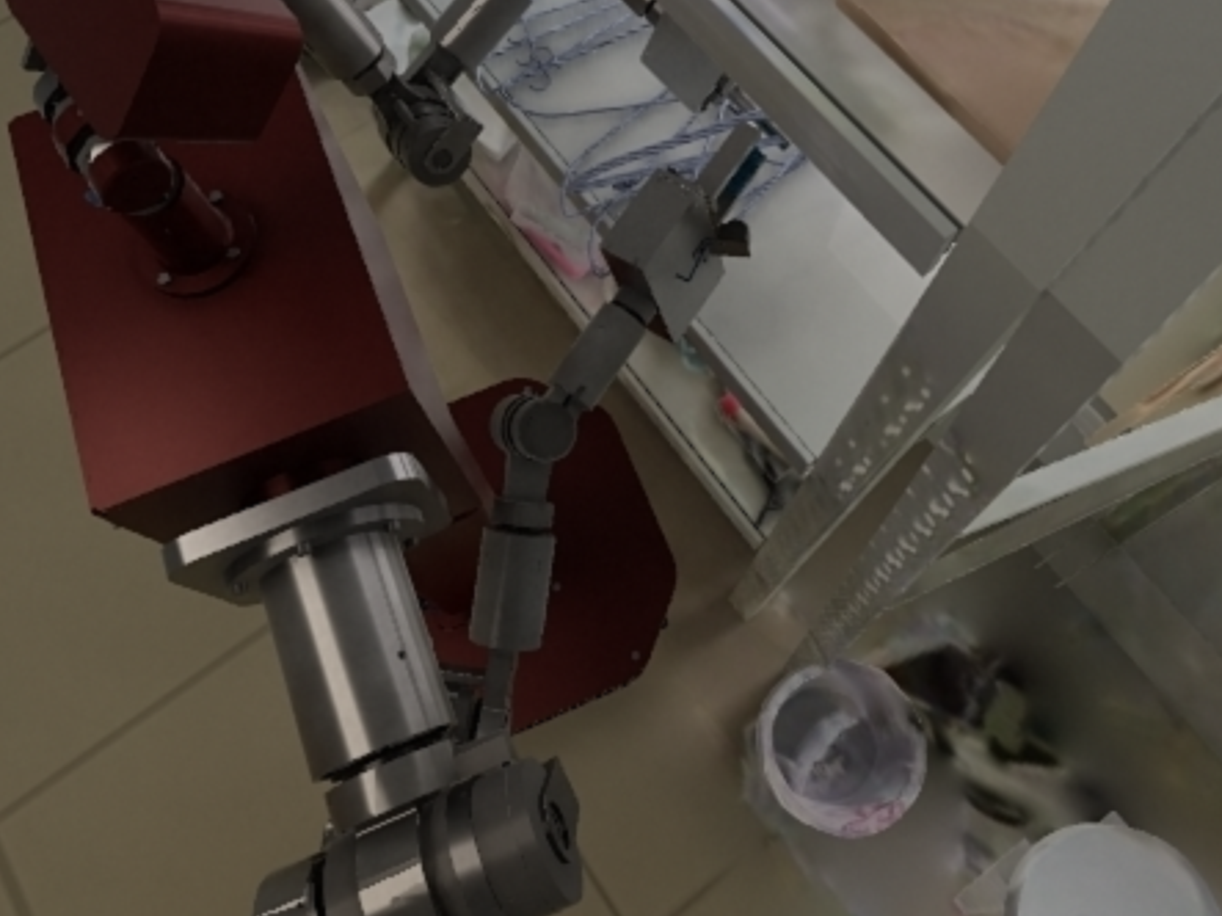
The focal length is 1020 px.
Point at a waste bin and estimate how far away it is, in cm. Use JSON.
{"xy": [817, 771], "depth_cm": 164.3}
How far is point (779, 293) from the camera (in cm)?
105.7
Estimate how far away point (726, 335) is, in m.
1.041
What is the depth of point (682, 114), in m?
1.145
